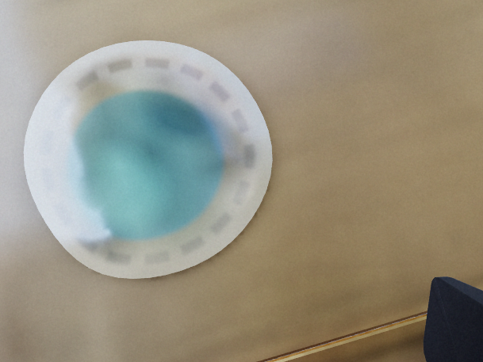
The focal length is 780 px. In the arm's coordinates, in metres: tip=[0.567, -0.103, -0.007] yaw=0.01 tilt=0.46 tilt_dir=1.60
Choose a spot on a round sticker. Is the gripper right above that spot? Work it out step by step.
Round sticker: at (136, 139)
Going straight down, the gripper lands at: (134, 257)
Gap right in the image ≈ 0.001 m
Gap up in the image ≈ 0.030 m
Image right, in the arm's axes = (cos(yaw), sin(yaw)) = (cos(0.01), sin(0.01)) = (1.000, 0.010)
Image up, in the arm's axes = (-sin(yaw), cos(yaw)) = (-0.010, 1.000)
Move = gap right × image right + gap up × image up = 0.001 × (1.000, 0.010) + 0.030 × (-0.010, 1.000) = (0.001, 0.030) m
Goal = tip + move = (0.567, -0.103) + (0.001, 0.030) = (0.568, -0.073) m
Distance to move = √(0.001² + 0.030²) = 0.030 m
Lined up (within 0.02 m)? 0.030 ≥ 0.02, so no
